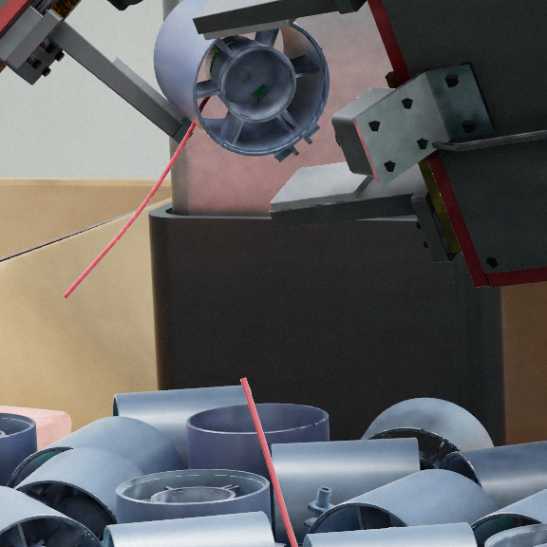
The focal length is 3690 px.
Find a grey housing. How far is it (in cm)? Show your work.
Location: (246, 66)
Endpoints: (154, 59), (326, 103)
Size in pixels = sqrt((326 - 154)^2 + (103 - 59)^2) = 178 px
Actual size ≈ 7.1 cm
Depth = focal length * actual size / size in pixels = 3690 * 7.1 / 178 = 147.2 cm
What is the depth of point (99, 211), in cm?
219.6
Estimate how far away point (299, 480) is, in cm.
131.4
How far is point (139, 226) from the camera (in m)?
2.049
